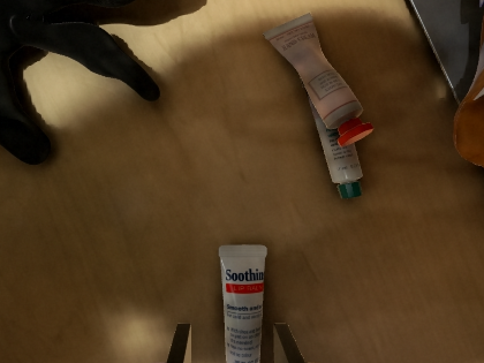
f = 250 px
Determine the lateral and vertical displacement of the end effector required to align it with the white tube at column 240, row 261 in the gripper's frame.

Right: 0.5 centimeters, up: 4.1 centimeters

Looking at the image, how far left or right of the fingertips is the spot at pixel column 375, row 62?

Right: 8.4 centimeters

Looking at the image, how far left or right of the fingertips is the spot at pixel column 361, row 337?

Right: 7.6 centimeters

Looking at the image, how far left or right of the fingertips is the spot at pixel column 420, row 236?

Right: 10.9 centimeters

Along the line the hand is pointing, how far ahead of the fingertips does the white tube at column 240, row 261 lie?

About 0.6 centimeters

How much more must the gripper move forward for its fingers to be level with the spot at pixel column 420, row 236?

About 0.9 centimeters

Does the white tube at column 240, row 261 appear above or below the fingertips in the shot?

Above

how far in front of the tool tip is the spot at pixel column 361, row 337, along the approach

About 1.1 centimeters

